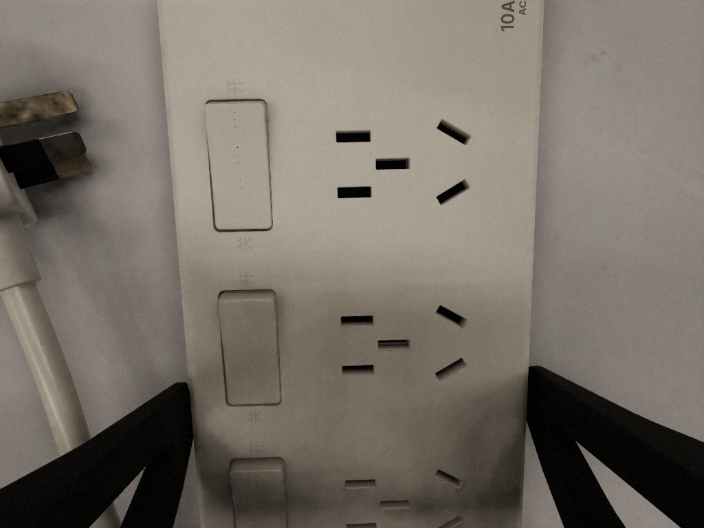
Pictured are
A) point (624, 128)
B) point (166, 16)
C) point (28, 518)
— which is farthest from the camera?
point (624, 128)

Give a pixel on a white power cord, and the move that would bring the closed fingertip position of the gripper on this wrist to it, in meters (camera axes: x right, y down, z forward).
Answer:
(26,172), offset (-0.090, -0.059, 0.001)

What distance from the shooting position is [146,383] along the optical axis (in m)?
0.136

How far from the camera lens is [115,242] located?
0.129 m

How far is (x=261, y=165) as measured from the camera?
0.099 m

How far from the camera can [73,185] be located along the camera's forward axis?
0.126 meters

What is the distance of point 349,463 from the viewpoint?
11.2 centimetres

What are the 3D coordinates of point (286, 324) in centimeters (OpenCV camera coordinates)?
(-1.6, 1.5, 10.6)

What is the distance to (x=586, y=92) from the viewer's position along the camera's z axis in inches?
4.86

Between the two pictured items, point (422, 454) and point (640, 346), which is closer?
point (422, 454)

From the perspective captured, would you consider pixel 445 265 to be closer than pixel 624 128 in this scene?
Yes

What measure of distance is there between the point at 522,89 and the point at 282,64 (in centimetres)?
5.5

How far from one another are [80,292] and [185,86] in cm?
7.5

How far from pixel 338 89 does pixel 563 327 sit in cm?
9.8

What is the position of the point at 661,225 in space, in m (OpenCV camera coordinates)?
(0.093, -0.012, 0.129)

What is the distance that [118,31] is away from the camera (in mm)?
120

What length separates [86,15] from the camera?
0.119 meters

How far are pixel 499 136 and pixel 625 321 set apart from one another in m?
0.077
